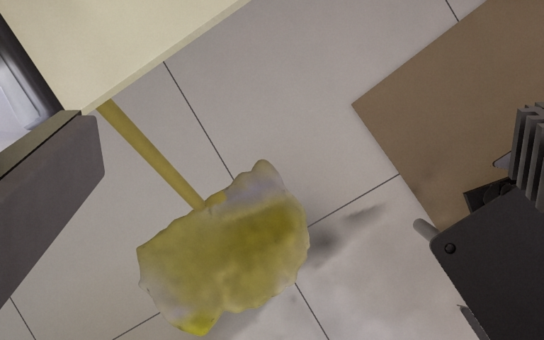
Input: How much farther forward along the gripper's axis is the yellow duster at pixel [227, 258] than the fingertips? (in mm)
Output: ~253 millimeters
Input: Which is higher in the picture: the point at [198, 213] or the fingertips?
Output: The fingertips
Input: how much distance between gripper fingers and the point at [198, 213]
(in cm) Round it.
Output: ~32 centimeters
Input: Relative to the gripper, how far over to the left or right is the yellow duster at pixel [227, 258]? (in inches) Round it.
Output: 2 inches to the left
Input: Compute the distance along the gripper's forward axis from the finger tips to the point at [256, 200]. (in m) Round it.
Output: ~0.27 meters
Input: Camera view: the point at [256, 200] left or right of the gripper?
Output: Left
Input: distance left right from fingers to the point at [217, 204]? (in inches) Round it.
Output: 2 inches to the left
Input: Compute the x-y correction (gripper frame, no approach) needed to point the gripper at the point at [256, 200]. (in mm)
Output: 27 millimeters to the left and 143 millimeters down
